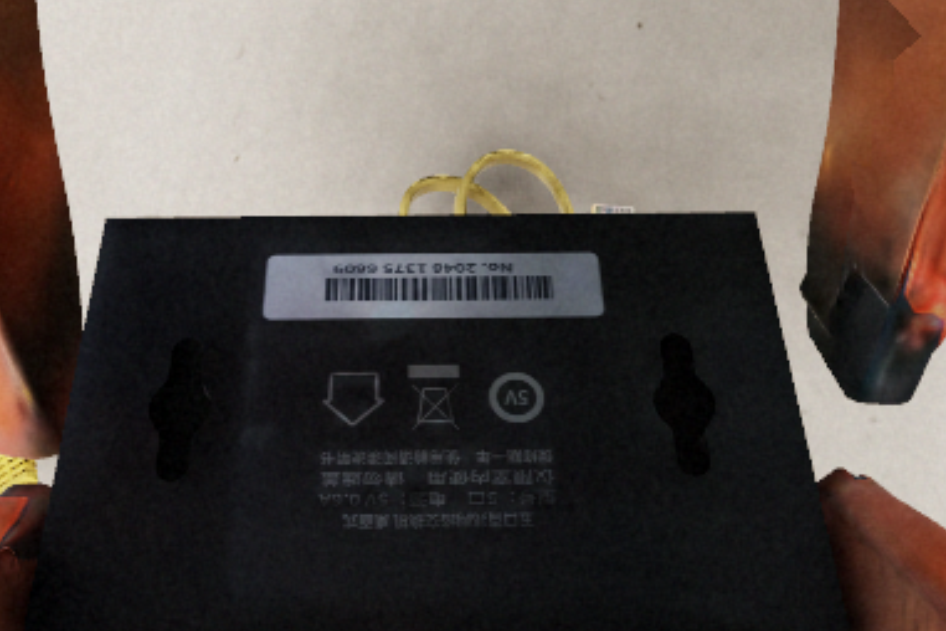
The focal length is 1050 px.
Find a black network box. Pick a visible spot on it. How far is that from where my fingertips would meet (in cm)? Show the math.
Where the fingertips would meet: pixel (435, 548), depth ≈ 12.2 cm
Black network box: pixel (574, 522), depth ≈ 11.0 cm
Ahead = object depth - fingertip depth = 11.0 - 12.2 = -1.2 cm
Right of the fingertips ≈ 1.5 cm
Down from the fingertips ≈ -0.6 cm
Distance = √(ahead² + right² + down²) = √((-1.2)² + 1.5² + (-0.6)²) = 2.0 cm
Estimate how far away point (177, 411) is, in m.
0.121
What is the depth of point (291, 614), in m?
0.105
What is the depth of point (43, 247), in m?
0.132
